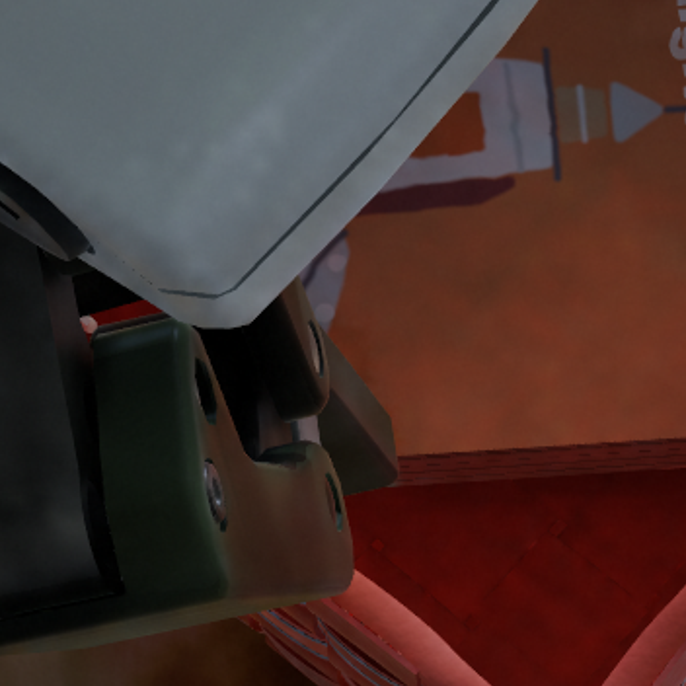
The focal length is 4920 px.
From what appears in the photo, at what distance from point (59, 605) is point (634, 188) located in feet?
0.643

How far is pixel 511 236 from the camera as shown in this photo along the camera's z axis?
23.35 inches

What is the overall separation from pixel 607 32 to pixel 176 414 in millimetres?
212

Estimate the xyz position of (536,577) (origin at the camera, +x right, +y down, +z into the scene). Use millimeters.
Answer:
(24, 30, 618)

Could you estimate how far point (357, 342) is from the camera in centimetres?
59.0

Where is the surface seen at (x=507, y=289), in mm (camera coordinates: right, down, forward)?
(20, -6, 591)

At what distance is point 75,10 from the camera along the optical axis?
294 mm

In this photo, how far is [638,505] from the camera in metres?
0.620

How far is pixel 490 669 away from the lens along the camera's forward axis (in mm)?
615

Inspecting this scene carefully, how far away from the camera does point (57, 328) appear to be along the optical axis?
1.313 ft

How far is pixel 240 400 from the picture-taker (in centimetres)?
45.0

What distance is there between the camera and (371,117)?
0.978 ft

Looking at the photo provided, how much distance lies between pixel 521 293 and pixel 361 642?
68mm

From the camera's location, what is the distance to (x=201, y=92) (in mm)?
293

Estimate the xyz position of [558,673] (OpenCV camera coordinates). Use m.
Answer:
(0.027, 0.041, 0.615)
